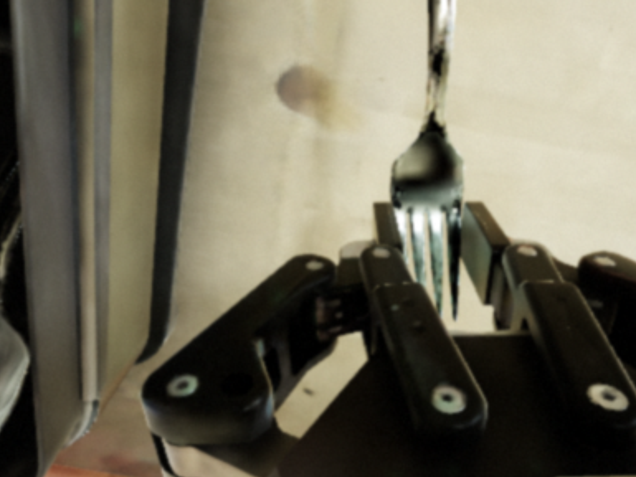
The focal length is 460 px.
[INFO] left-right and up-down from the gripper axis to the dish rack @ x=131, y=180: 5 inches to the left, 0 inches up.
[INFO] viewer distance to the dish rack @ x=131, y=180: 8 inches.
